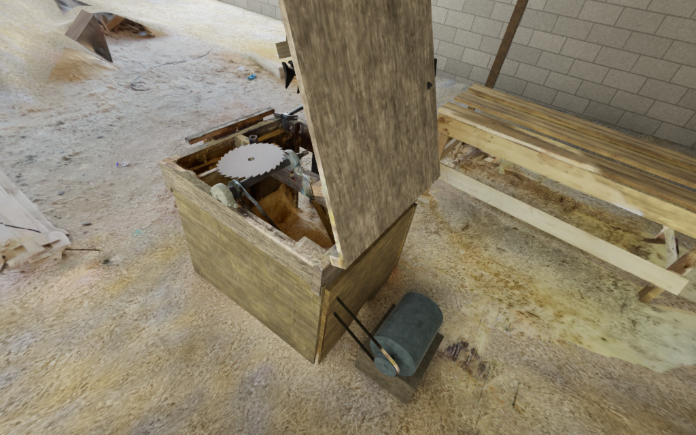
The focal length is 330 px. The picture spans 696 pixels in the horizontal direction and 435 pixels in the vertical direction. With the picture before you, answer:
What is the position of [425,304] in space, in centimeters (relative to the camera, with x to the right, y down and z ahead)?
(33.4, 37.5, 143.4)

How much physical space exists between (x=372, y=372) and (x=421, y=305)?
1.240 feet

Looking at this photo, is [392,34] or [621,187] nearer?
[392,34]

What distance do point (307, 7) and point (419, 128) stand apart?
0.680 m

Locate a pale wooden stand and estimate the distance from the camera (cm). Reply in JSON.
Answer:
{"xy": [540, 156], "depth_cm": 193.3}

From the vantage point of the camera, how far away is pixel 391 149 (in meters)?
1.196

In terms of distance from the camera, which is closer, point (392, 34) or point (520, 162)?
point (392, 34)

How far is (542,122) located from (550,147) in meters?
0.361

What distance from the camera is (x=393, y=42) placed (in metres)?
1.100

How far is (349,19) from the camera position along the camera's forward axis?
0.911 meters

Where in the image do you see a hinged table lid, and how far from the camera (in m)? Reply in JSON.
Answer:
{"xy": [357, 127], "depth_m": 1.016}

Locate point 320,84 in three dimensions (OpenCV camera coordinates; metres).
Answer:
(-0.072, -0.347, 0.865)

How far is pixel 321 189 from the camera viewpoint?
0.970 metres

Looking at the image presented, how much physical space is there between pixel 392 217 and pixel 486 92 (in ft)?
6.003

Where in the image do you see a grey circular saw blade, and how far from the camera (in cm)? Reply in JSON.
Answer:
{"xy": [262, 160], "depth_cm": 146.5}

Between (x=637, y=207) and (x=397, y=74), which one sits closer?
(x=397, y=74)

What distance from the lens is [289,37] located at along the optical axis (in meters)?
0.775

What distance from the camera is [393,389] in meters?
1.447

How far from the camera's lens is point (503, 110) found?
2.304m

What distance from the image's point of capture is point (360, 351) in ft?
4.767
